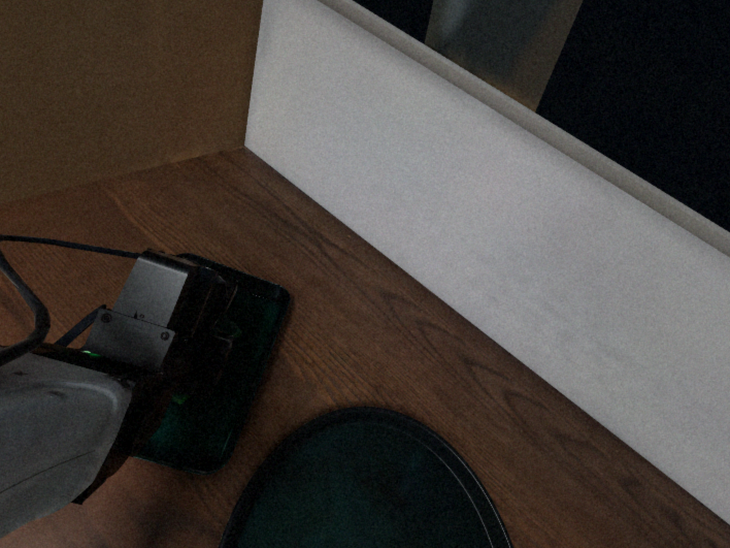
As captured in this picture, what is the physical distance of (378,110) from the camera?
591mm

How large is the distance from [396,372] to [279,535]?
272mm

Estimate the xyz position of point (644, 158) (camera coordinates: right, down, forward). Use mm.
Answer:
(394, -164, 467)

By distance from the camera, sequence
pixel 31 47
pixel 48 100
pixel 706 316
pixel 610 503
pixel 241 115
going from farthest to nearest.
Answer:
pixel 241 115, pixel 610 503, pixel 706 316, pixel 48 100, pixel 31 47

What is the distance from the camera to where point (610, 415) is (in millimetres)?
646

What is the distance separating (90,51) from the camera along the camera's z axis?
44.2cm

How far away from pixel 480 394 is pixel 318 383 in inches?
11.91

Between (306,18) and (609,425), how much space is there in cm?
96.3

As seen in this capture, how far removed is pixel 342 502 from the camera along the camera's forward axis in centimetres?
40.3

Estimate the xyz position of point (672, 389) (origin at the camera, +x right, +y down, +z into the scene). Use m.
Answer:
(0.514, 0.193, 0.565)

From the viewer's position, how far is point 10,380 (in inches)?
4.60

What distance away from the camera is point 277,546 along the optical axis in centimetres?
35.3

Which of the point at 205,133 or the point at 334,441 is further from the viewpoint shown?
the point at 205,133

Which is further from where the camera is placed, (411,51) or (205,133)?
(205,133)

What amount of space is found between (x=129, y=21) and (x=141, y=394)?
1.832ft

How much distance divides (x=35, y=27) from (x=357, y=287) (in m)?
0.576

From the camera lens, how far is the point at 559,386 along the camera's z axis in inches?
26.55

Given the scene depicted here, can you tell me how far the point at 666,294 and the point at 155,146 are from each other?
910 mm

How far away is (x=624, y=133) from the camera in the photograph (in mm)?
465

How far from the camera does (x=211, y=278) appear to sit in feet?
0.886

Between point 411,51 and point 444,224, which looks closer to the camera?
point 411,51

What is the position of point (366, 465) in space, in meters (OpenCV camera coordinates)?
(0.001, 0.255, 0.440)

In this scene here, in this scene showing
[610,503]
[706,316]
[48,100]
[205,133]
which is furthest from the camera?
[205,133]
